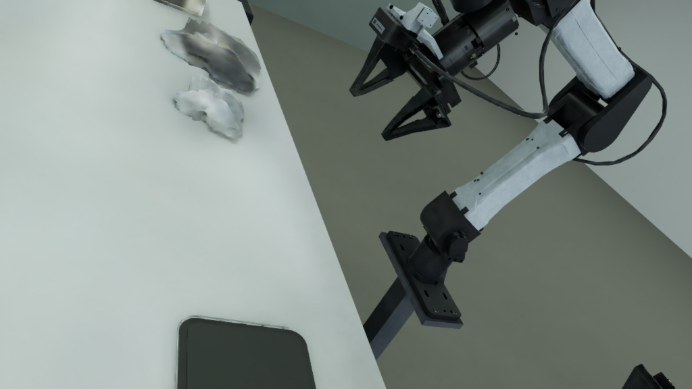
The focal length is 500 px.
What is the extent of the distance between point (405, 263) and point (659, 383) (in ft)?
1.993

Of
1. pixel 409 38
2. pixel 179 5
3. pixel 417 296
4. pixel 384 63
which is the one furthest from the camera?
pixel 179 5

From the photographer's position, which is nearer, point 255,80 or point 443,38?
point 443,38

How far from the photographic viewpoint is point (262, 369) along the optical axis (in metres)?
0.587

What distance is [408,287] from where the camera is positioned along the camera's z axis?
843 mm

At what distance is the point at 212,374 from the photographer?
552mm

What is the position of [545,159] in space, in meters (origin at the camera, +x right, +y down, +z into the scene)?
(0.300, -0.052, 0.759)

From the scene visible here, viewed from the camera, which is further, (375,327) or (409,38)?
(375,327)

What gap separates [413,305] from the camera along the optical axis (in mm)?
821

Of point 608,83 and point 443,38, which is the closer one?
point 443,38

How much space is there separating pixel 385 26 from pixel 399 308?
1.707 ft

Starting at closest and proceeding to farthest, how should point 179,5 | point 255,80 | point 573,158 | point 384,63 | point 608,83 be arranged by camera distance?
1. point 384,63
2. point 608,83
3. point 573,158
4. point 255,80
5. point 179,5

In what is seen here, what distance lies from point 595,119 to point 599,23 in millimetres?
140

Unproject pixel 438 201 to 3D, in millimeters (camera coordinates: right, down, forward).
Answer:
(150, 11, 817)

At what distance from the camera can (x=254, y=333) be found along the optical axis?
62.5 centimetres

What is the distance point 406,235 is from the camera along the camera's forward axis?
0.957 m

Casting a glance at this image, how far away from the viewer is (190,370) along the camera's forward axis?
543 mm

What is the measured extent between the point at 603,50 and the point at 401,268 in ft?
1.486

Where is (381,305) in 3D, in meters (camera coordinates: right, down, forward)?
(0.065, 0.205, 0.930)

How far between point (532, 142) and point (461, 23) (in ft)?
0.832

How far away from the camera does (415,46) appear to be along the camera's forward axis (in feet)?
1.759

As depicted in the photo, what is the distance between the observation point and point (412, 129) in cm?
61.0

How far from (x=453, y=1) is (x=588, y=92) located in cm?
33.7
